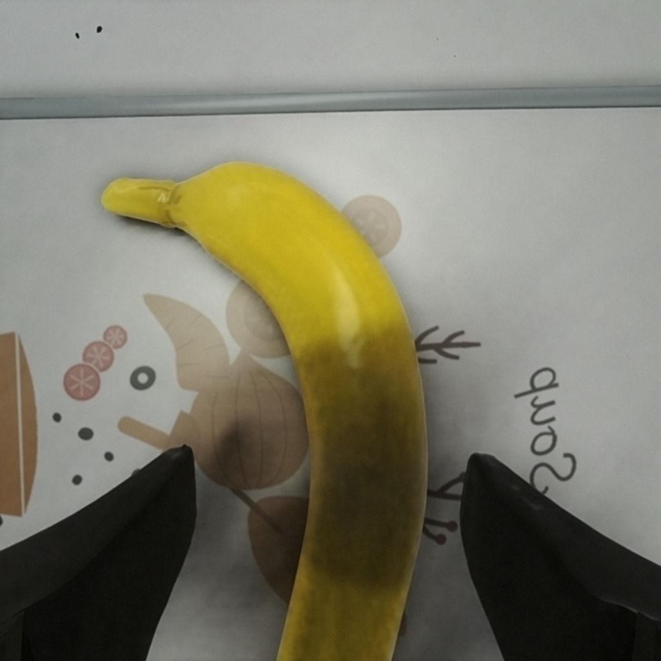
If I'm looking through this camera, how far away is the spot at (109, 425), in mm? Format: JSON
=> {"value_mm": 159}
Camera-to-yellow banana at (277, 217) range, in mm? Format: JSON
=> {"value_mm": 126}
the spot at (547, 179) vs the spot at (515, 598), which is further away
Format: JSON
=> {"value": "spot at (547, 179)"}
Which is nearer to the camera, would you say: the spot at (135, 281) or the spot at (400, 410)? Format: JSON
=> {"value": "spot at (400, 410)"}
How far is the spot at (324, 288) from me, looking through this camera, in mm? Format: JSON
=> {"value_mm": 124}
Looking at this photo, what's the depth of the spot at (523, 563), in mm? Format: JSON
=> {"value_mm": 84}
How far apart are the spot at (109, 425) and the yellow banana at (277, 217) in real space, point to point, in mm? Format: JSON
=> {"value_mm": 89}
